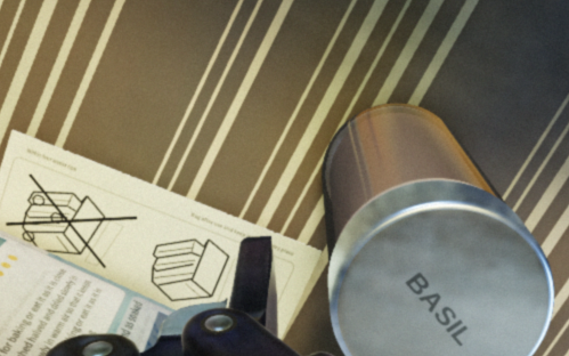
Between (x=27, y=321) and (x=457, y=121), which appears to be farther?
(x=457, y=121)

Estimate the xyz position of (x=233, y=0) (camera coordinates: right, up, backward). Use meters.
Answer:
(-0.015, 0.051, -0.223)

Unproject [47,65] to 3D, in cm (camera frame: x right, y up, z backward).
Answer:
(-7.1, 3.4, -23.0)

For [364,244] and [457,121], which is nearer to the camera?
[364,244]

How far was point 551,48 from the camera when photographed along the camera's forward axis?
225mm

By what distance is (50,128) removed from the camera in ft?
0.774

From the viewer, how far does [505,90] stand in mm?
229

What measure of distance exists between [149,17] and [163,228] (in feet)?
0.215

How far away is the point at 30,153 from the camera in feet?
0.775

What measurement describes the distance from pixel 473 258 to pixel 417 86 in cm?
9.4

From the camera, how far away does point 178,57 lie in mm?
228

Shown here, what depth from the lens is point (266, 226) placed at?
24.4cm

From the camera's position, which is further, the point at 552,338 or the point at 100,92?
the point at 552,338

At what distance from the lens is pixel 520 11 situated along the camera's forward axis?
222mm

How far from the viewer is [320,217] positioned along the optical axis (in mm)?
243

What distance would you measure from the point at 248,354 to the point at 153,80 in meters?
0.136

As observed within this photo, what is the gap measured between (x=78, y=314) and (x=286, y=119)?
84 mm

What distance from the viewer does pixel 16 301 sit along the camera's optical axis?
0.211 meters

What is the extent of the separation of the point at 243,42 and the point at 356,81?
3.6cm

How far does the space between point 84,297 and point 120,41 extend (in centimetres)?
7.7

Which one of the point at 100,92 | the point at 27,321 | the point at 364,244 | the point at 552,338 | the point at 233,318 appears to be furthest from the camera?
the point at 552,338

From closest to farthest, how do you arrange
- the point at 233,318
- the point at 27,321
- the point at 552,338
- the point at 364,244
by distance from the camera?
1. the point at 233,318
2. the point at 364,244
3. the point at 27,321
4. the point at 552,338

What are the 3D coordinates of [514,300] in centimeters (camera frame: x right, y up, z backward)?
(4.5, -2.4, -14.9)
